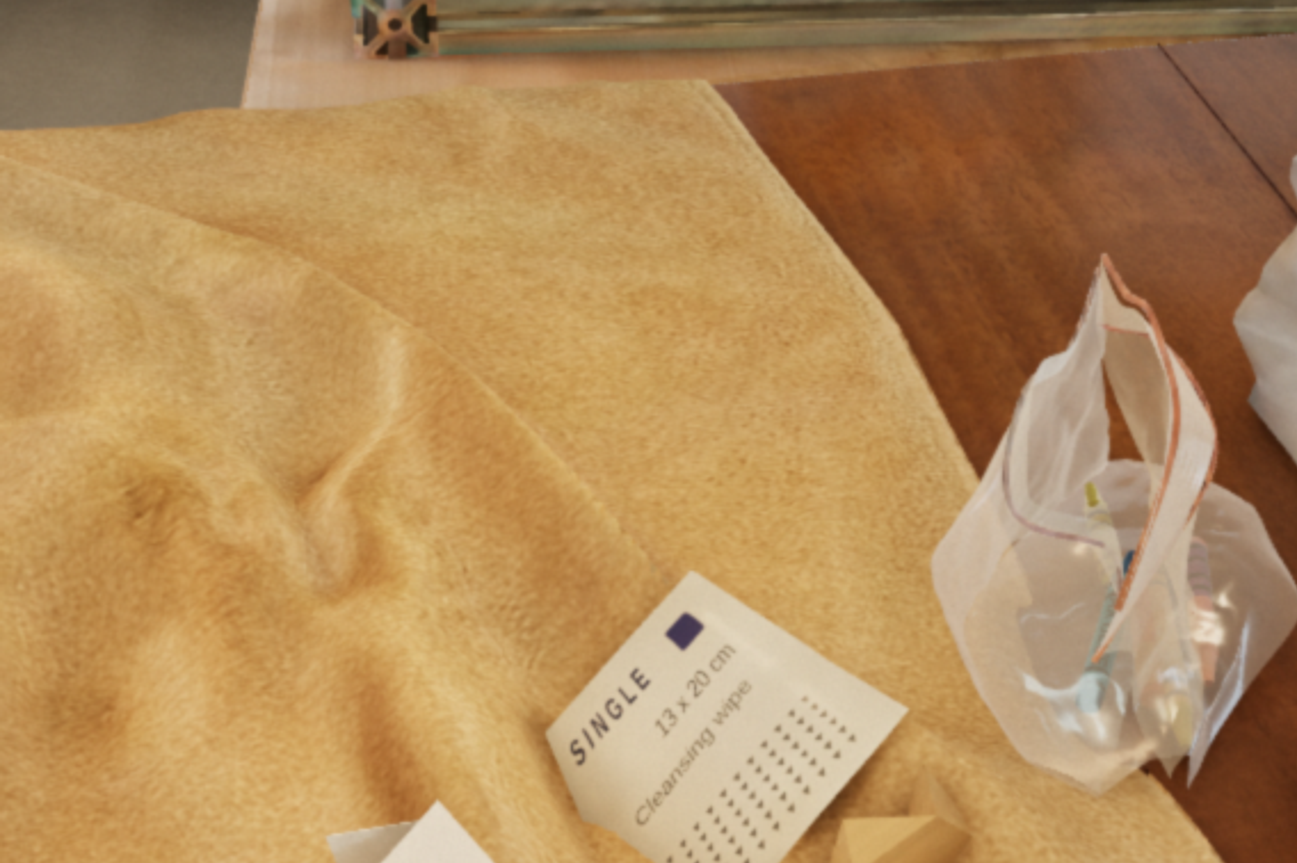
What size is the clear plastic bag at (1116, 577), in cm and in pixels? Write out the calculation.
Actual size ≈ 10.8 cm
Edges: (1014, 748), (1212, 417)
Apparent size = √((1212 − 1014)² + (748 − 417)²) = 386 px
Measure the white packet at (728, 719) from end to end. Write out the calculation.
Actual size ≈ 7.4 cm
Edges: (625, 842), (796, 639)
Apparent size = √((796 − 625)² + (842 − 639)²) = 265 px
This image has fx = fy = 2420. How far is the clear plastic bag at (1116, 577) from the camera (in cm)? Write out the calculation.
Distance = focal length × actual size / apparent size = 2420 × 10.8 / 386 = 67.7 cm
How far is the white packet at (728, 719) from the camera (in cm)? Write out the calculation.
Distance = focal length × actual size / apparent size = 2420 × 7.4 / 265 = 67.6 cm
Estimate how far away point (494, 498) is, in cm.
72.7
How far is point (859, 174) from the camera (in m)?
0.946
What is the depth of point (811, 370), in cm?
82.7
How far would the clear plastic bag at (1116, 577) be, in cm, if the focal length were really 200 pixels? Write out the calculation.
Distance = focal length × actual size / apparent size = 200 × 10.8 / 386 = 5.6 cm
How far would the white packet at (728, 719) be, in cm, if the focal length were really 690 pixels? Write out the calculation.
Distance = focal length × actual size / apparent size = 690 × 7.4 / 265 = 19.3 cm
